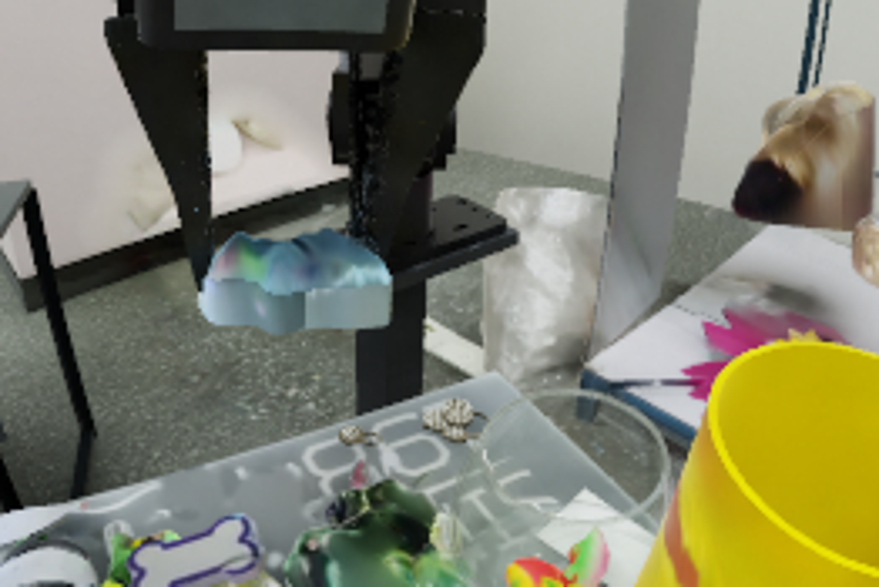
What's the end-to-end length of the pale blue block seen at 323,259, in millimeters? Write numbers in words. forty-eight millimetres
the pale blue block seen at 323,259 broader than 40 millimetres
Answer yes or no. no
